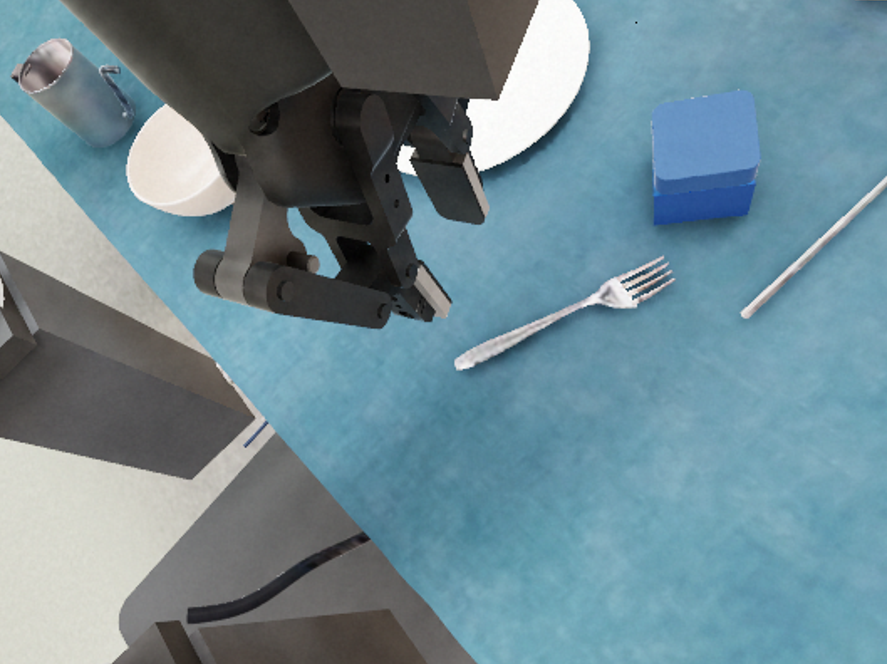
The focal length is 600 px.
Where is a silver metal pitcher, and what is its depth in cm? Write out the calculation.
Pixel: (88, 109)
Endpoints: (56, 117), (98, 67)
Size in the image = √((98 - 56)² + (117 - 67)²) = 65 px
True size ≈ 6.6 cm
Distance from the camera = focal length × true size / size in the image = 600 × 6.6 / 65 = 60.9 cm
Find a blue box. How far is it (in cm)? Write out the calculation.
Pixel: (713, 146)
Endpoints: (696, 97), (710, 217)
Size in the image = √((710 - 696)² + (217 - 97)²) = 121 px
True size ≈ 7.8 cm
Distance from the camera = focal length × true size / size in the image = 600 × 7.8 / 121 = 38.7 cm
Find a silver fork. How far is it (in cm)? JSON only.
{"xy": [607, 292], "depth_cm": 42.2}
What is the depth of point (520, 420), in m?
0.419
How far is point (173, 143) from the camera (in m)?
0.570
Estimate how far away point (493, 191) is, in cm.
48.2
